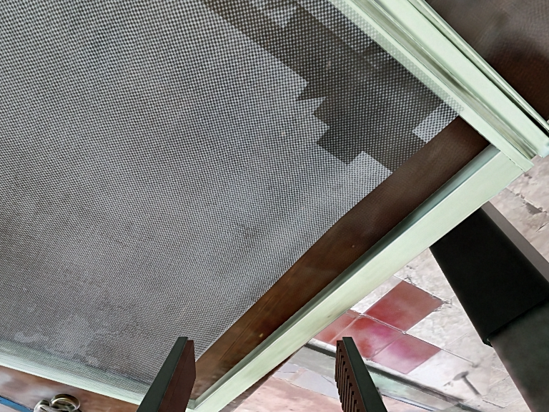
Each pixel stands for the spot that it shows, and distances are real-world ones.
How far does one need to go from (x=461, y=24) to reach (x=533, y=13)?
0.057 metres

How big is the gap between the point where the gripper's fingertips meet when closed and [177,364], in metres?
0.044

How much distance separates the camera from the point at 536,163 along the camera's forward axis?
127.0cm

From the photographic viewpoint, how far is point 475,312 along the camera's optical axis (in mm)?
655

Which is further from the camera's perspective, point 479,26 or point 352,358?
point 479,26

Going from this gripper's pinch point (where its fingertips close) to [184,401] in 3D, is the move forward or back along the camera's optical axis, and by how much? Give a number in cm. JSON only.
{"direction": "back", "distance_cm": 2.5}

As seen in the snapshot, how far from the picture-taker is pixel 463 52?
27.3 centimetres

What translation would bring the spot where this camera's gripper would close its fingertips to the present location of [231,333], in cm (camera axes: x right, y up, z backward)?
(-6.4, -12.9, -35.5)

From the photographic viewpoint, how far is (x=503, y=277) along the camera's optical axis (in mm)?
635

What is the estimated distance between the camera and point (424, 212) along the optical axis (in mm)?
366

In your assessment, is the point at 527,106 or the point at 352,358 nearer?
the point at 352,358

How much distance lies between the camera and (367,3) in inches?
10.21

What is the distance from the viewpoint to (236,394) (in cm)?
58.8

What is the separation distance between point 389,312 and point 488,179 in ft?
5.281

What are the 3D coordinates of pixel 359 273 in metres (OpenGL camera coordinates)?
(0.108, -0.085, -0.415)

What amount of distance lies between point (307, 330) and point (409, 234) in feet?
0.691

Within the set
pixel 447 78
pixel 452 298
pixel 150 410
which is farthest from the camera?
pixel 452 298

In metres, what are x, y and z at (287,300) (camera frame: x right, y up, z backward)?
(0.018, -0.135, -0.474)

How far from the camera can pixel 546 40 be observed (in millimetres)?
284

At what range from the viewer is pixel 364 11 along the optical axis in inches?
10.33

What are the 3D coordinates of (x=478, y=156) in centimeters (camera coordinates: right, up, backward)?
(21.0, 5.1, -34.0)

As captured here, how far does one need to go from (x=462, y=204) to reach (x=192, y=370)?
323mm

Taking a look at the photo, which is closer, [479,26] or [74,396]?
[479,26]

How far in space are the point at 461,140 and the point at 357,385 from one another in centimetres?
29.4

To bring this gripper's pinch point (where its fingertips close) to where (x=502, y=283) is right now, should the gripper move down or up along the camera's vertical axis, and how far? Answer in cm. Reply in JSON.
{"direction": "down", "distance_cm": 7.6}

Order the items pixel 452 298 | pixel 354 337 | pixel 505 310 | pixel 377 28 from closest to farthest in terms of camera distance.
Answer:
pixel 377 28, pixel 505 310, pixel 452 298, pixel 354 337

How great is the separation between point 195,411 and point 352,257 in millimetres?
455
